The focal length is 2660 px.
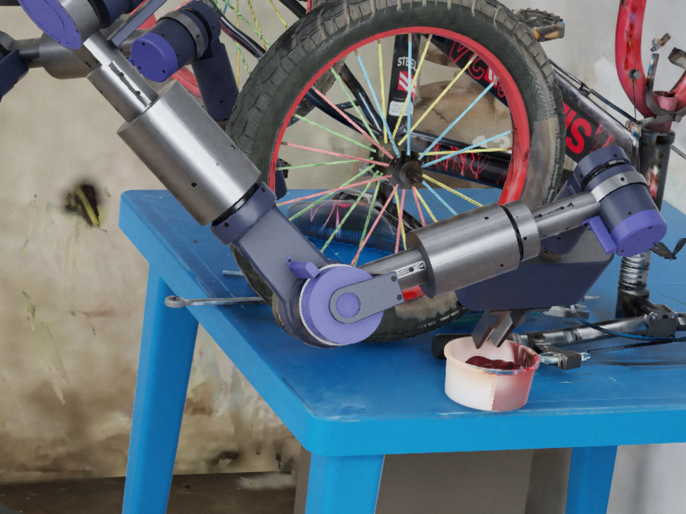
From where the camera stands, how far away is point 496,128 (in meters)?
3.977

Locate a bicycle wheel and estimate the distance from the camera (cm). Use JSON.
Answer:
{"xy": [531, 182], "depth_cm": 313.1}

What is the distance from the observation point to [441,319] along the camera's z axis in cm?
313.3

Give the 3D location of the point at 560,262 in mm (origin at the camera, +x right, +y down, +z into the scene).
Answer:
(233, 6, 2844)

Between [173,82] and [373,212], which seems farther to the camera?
[373,212]

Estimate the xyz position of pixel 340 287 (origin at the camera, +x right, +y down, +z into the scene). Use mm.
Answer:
(-2, 29, 2508)

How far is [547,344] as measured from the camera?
310.9 cm

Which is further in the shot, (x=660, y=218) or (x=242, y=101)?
(x=242, y=101)

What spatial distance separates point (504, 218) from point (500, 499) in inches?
61.99

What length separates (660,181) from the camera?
3.168m

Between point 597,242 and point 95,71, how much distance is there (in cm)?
65.1

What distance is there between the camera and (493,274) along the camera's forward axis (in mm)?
2675

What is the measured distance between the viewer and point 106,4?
2489mm

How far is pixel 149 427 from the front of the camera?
3.623 meters

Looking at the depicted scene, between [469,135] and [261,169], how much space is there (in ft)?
3.414

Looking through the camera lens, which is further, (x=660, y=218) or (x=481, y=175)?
(x=481, y=175)

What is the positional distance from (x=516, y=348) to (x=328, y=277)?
0.566 m

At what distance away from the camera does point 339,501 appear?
297.8 cm
